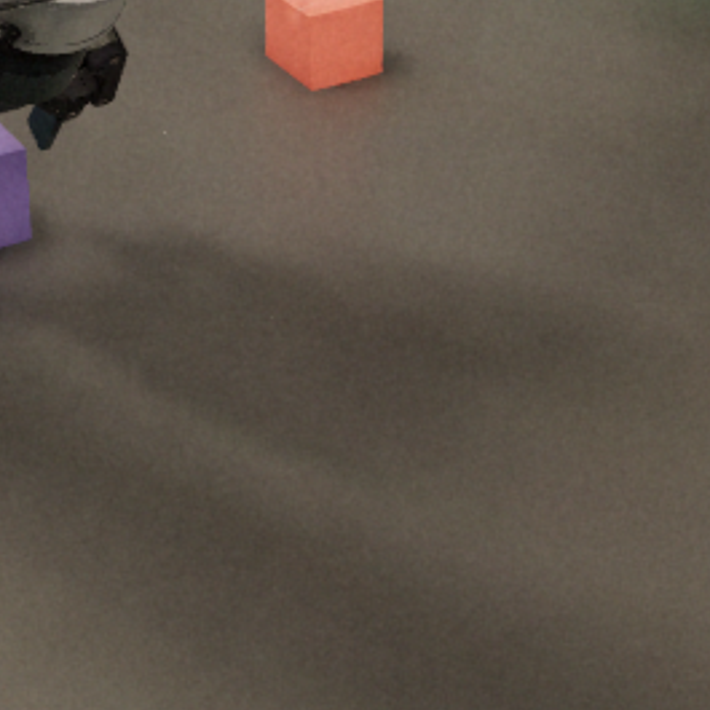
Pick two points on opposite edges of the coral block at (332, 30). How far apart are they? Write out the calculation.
True size ~ 8.4 cm
Edge pixels: (265, 30), (383, 30)
Size in the image = 383 - 265 = 118 px
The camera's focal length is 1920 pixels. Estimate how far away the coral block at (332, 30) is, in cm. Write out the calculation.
Depth = focal length * true size / size in the image = 1920 * 8.4 / 118 = 136.7 cm
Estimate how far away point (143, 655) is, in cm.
85.9
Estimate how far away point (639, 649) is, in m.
0.86
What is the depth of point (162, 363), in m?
1.05
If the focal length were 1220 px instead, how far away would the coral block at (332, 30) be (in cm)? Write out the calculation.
Depth = focal length * true size / size in the image = 1220 * 8.4 / 118 = 86.8 cm
